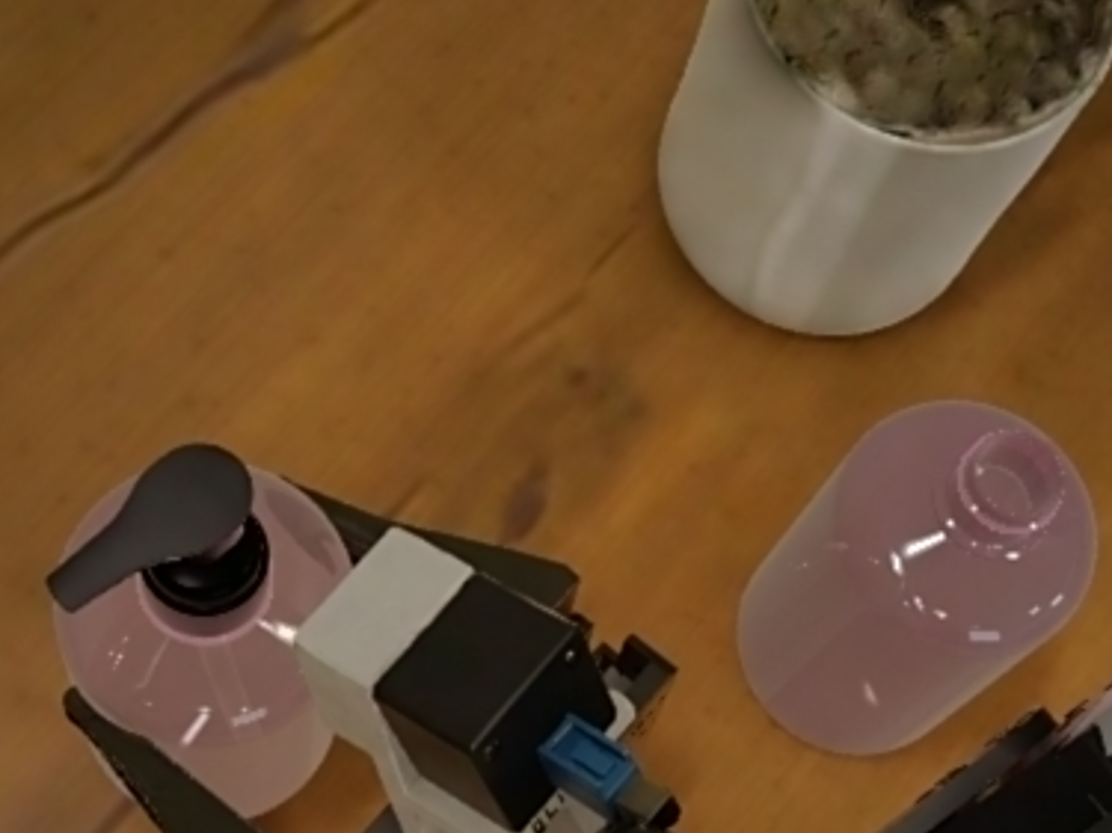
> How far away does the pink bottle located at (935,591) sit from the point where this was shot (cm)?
48.0 centimeters
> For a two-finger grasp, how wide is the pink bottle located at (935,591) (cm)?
6.1 centimeters
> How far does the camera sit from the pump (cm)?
41.2 centimeters
